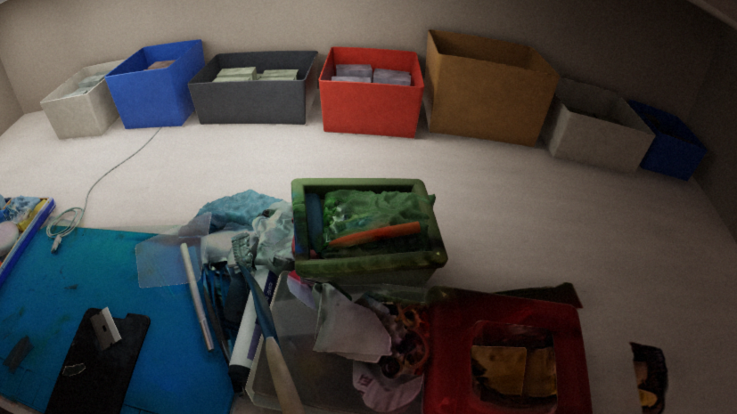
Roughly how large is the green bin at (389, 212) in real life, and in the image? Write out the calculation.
Real size ~ 10.3 cm
Edge pixels: (294, 233), (440, 233)
Size in pixels = 440 - 294 = 146 px
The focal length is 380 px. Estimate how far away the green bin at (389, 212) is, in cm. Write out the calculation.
Distance = focal length * real size / size in pixels = 380 * 10.3 / 146 = 26.8 cm
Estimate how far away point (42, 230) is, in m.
0.370
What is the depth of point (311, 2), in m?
0.446
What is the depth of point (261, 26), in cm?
48.2
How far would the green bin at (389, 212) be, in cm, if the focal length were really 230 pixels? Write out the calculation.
Distance = focal length * real size / size in pixels = 230 * 10.3 / 146 = 16.2 cm
